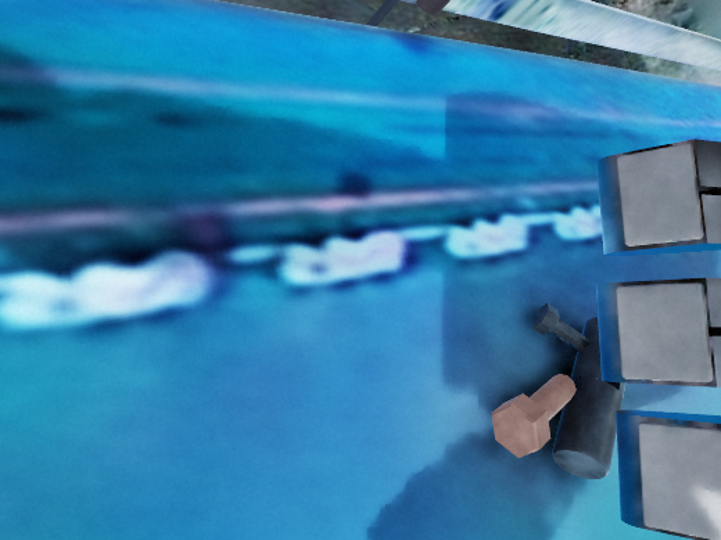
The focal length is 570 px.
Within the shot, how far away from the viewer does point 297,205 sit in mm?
203

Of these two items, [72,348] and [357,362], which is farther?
[357,362]

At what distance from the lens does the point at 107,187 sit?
0.17 metres

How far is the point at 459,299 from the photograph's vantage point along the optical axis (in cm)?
22.9

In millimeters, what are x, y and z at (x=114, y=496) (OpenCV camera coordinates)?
(-60, 55, 150)

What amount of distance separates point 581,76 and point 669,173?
0.748 feet

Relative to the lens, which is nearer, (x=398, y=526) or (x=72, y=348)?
(x=72, y=348)

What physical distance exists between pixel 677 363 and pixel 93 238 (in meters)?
0.16

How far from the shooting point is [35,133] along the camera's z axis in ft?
0.55

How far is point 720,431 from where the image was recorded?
137 millimetres

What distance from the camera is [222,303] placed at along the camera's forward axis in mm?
179

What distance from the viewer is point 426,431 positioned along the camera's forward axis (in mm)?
202

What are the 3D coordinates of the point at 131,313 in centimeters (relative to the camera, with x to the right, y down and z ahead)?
(-6.3, 1.2, 16.5)

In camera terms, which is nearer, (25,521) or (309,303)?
(25,521)

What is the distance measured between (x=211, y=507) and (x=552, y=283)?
0.17 metres

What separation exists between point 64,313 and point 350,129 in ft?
0.40

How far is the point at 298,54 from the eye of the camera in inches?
8.89
